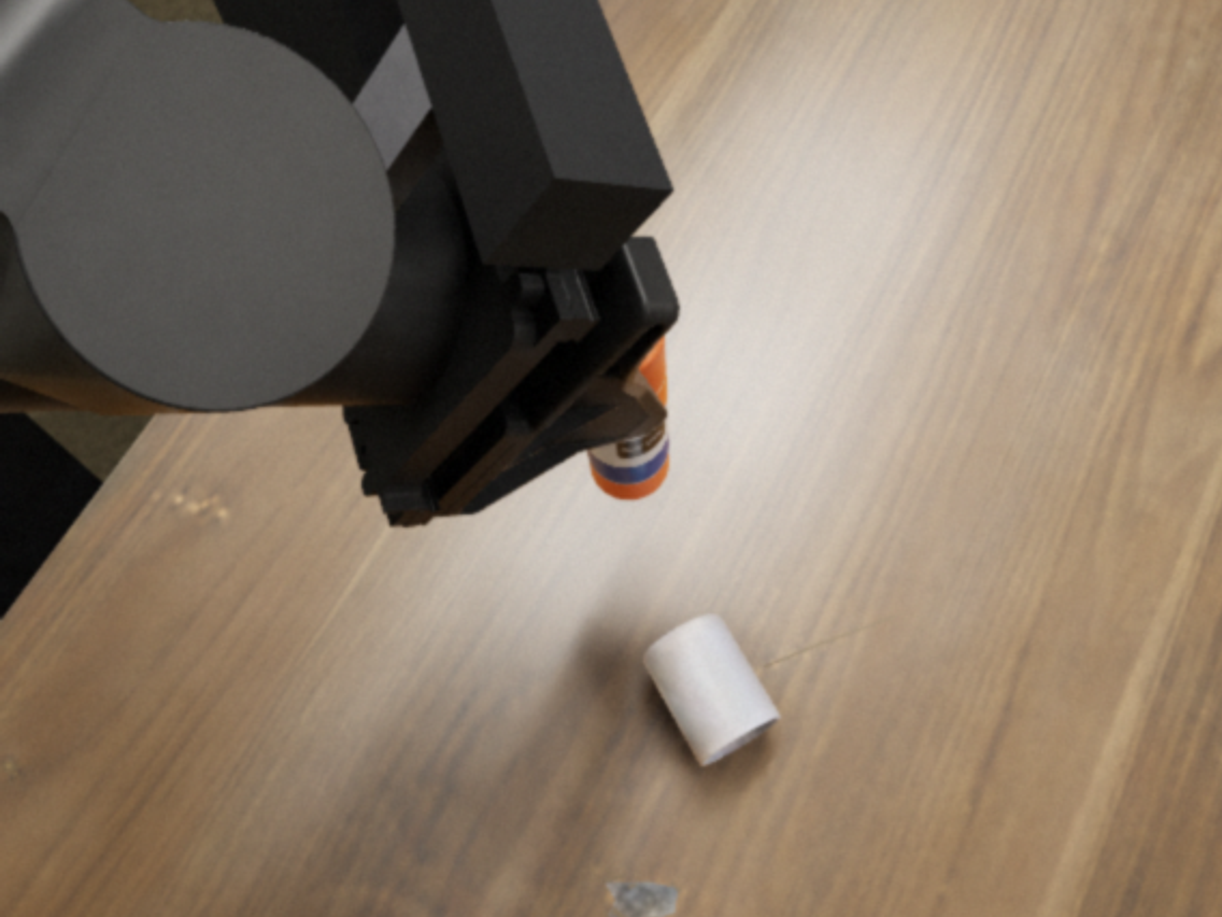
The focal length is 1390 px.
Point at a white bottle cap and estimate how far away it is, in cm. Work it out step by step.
Position in the image: (715, 664)
Edge pixels: (669, 710), (748, 664)
Size in the image = √((748 - 669)² + (710 - 664)²) = 91 px
Real size ≈ 3.3 cm
Distance = focal length × real size / size in the image = 1390 × 3.3 / 91 = 50.4 cm
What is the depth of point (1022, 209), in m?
0.615
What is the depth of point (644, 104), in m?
0.633
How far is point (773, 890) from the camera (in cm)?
49.8
